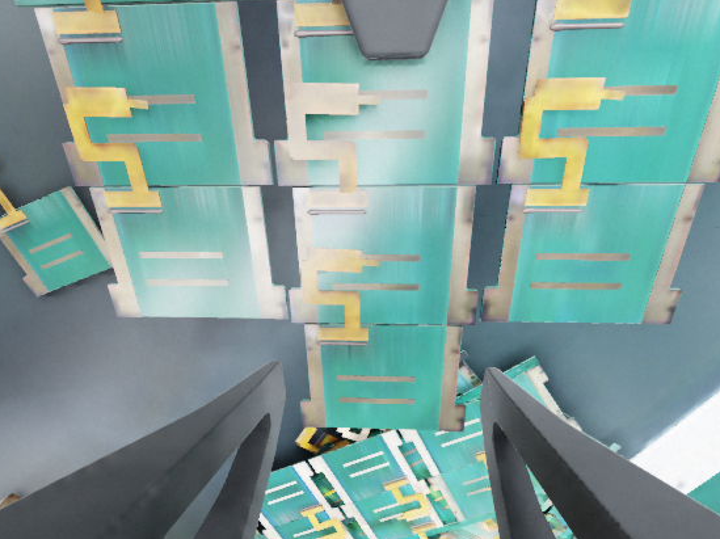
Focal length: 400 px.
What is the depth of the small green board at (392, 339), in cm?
11.8
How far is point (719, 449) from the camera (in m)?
0.230
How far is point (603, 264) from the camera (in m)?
0.107
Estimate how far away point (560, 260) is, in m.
0.108
